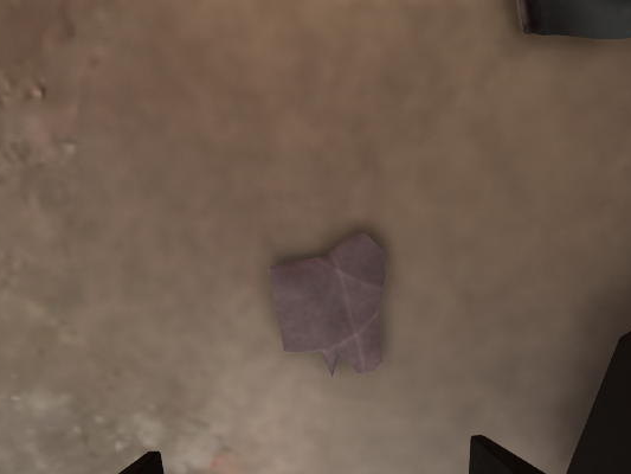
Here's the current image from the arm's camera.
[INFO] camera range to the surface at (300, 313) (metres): 0.18
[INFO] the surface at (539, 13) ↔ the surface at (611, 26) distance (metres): 0.03
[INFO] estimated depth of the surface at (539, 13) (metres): 0.15
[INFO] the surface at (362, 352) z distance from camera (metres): 0.18
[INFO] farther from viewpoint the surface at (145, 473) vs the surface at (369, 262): surface at (369, 262)
